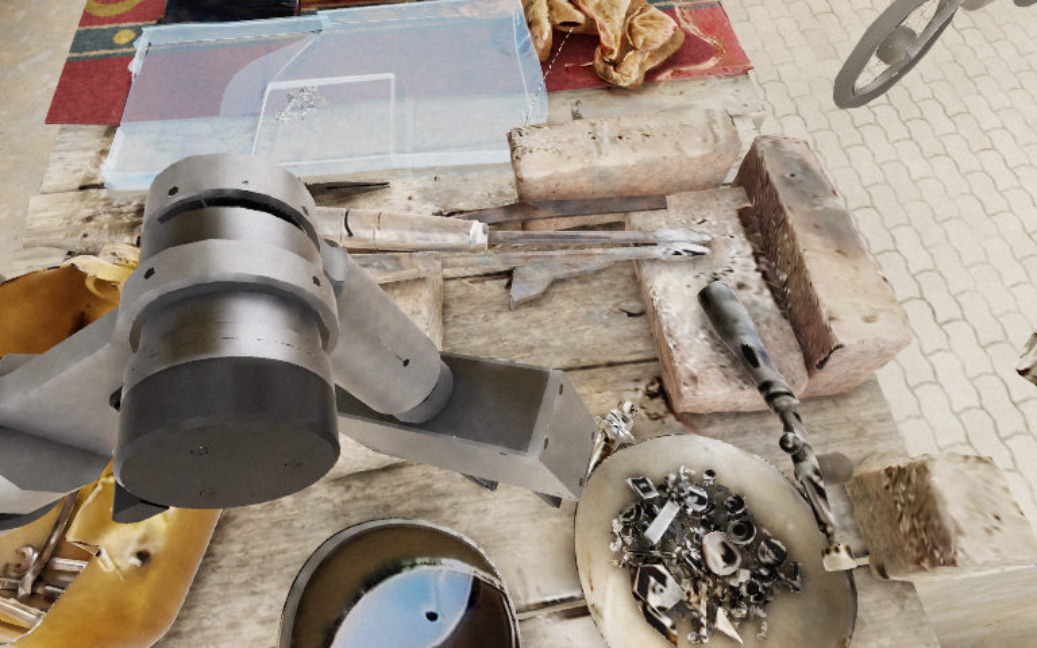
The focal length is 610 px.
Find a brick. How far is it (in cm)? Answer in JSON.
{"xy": [867, 326], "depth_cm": 46.4}
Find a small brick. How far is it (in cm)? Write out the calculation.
Pixel: (979, 509)
Opposite edges: (858, 525), (1015, 498)
Size in the image = √((1015 − 858)² + (525 − 498)²) = 159 px
Real size ≈ 11.0 cm
Depth = focal length × real size / size in the image = 610 × 11.0 / 159 = 42.2 cm
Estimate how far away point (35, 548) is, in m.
0.478
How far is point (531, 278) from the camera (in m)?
0.603
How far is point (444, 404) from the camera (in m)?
0.296
